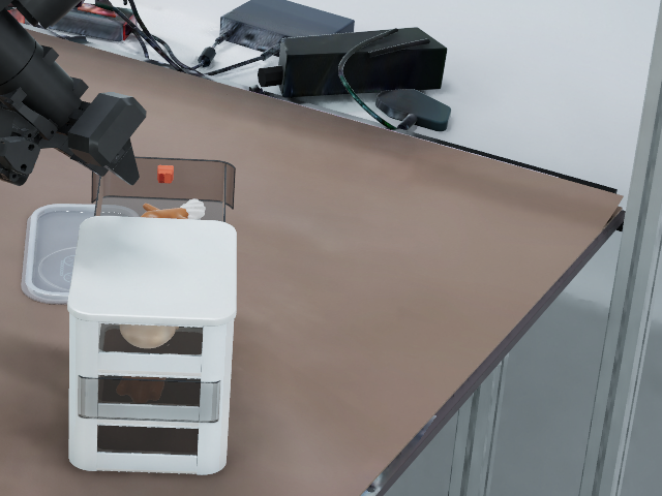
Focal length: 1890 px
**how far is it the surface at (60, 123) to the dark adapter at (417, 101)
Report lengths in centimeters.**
76 centimetres.

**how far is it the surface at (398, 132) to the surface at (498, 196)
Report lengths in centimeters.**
16 centimetres.

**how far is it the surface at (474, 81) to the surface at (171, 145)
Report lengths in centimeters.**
45 centimetres.

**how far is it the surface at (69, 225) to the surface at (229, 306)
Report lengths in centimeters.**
46 centimetres.

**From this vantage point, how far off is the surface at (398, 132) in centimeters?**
218 centimetres.

